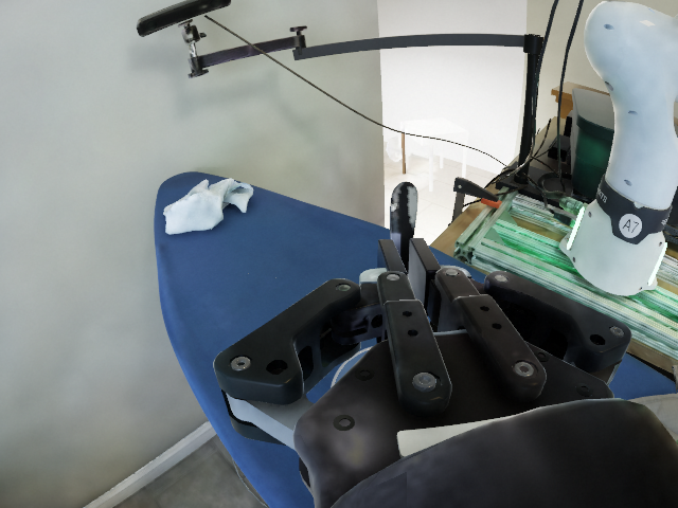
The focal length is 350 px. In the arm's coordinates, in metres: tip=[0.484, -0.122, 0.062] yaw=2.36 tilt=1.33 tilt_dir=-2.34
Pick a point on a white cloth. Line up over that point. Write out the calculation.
White cloth: pixel (190, 212)
Where the gripper would land: (392, 388)
Error right in the picture ≈ -0.253 m
Error up in the picture ≈ 0.284 m
Picture right, in the arm's axes = (cos(yaw), sin(yaw)) = (cos(2.36), sin(2.36)) = (-0.710, 0.704)
Picture up, in the arm's axes = (-sin(yaw), cos(yaw)) = (-0.704, -0.710)
Move = error right × picture right + error up × picture up = -0.253 × (-0.710, 0.704) + 0.284 × (-0.704, -0.710) = (-0.020, -0.380) m
Target = tip + move = (0.484, -0.122) + (-0.020, -0.380) = (0.464, -0.502) m
Length of the move = √((-0.020)² + (-0.380)²) = 0.381 m
Lined up to begin with (within 0.02 m)? 0.381 ≥ 0.02, so no
